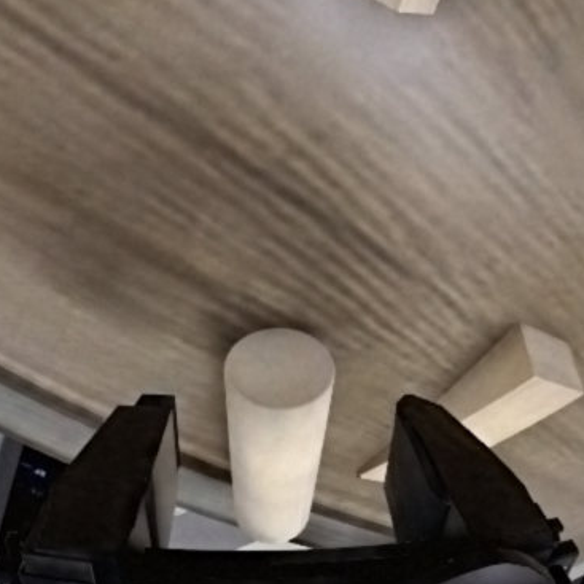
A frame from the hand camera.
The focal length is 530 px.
Q: Of the wooden block located at <527, 387> and the spot at <231, 145>, which has the smaller depth? Format: JSON
A: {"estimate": "spot at <231, 145>"}
Q: Tell which is farther away: the spot at <244, 269> or the wooden cylinder located at <276, 495>. Format: JSON
A: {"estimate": "wooden cylinder located at <276, 495>"}
Q: At what distance from the camera does the spot at <307, 406> appear? Use cm. Format: JSON
A: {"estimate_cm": 13.0}
Q: Determine whether the spot at <449, 158> is located at a distance greater than 7.5 cm from the camera. Format: JSON
A: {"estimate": true}
Q: The spot at <252, 3> vs the spot at <256, 144>, which is nearer the lens? Format: JSON
A: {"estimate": "spot at <252, 3>"}
Q: camera to the spot at <470, 541> distance pls
Use cm. Format: JSON
A: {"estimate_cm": 7.5}
Q: If you measured straight from the spot at <244, 269> to the wooden cylinder located at <276, 495> with a ruler, what would you get? Use cm. Format: JSON
A: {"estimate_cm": 7.4}
Q: What is the Euclidean distance between the spot at <231, 145> and the wooden block located at <527, 387>? Use cm. Format: JSON
A: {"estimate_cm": 11.1}
